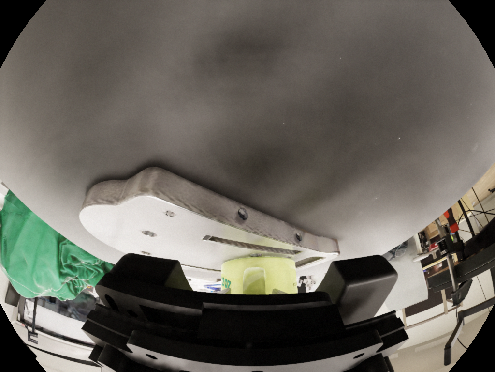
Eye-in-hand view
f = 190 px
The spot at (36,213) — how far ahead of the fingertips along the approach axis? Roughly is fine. About 3 centimeters
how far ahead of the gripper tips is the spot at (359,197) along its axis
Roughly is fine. About 2 centimeters
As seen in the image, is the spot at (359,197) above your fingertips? Yes
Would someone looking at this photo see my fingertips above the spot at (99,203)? No
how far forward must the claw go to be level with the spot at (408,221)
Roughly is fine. About 6 centimeters
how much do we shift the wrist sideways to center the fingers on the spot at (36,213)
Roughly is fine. 36 centimeters left
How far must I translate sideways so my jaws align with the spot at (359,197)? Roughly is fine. 9 centimeters right
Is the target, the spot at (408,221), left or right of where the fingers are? Right
